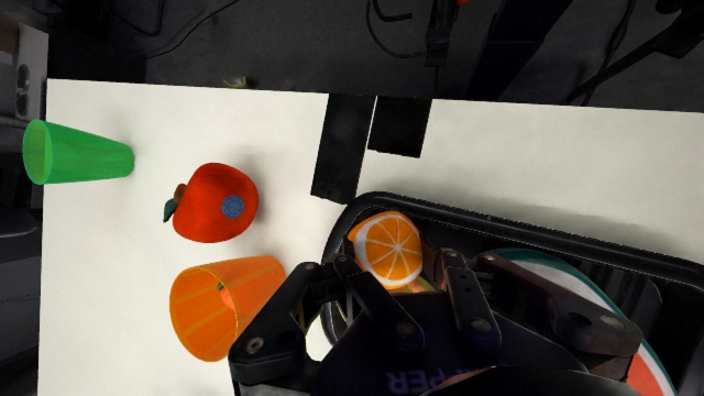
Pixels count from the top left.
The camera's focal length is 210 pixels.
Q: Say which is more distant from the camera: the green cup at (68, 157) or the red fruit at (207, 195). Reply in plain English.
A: Of the green cup at (68, 157) and the red fruit at (207, 195), the one with the larger depth is the green cup.
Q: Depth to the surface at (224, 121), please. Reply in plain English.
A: The surface at (224, 121) appears at a camera distance of 262 mm.
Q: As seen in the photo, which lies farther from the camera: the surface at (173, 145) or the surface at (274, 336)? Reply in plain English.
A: Ranking the surface at (173, 145) and the surface at (274, 336) by depth, the farther comes out as the surface at (173, 145).
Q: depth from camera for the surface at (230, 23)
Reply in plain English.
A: Relative to the camera, the surface at (230, 23) sits at a depth of 1247 mm.
